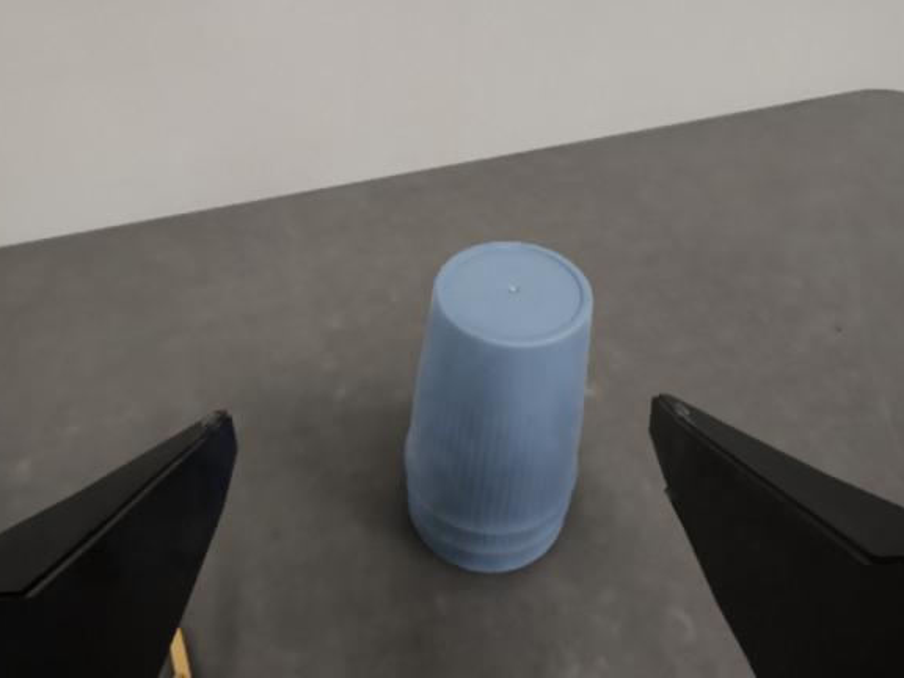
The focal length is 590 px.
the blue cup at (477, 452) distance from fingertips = 4.1 in
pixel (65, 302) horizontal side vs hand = Left
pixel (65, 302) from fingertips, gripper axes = 10.4 in to the left, 3.4 in down, 11.5 in forward
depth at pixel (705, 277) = 17.5 in
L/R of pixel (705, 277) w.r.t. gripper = Right
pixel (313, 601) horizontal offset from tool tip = 2.3 in to the left
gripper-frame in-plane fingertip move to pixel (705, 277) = 8.1 in to the right, 3.0 in down
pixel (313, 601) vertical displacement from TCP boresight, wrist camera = 6.3 in down
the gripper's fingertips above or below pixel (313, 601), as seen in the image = Above
